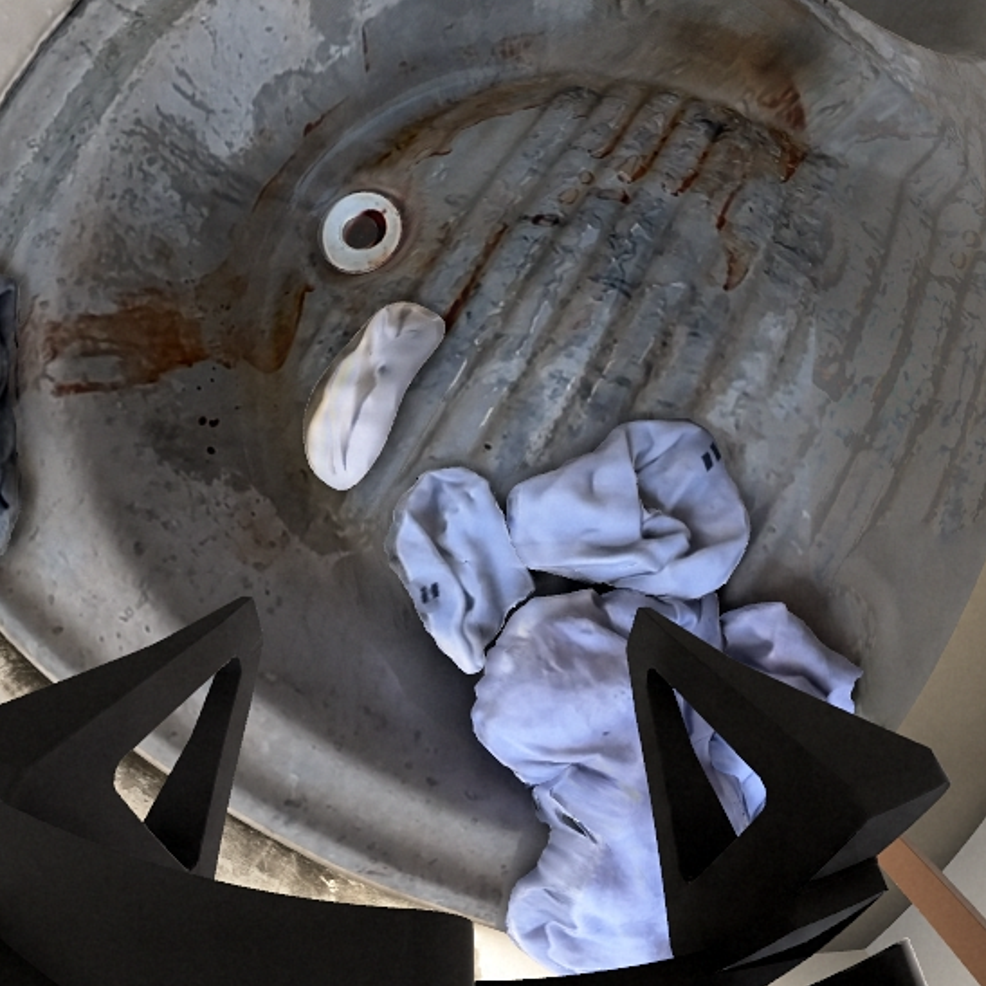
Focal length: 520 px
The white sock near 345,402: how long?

117 mm

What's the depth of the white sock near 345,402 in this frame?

293 mm

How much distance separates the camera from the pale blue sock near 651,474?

269 mm

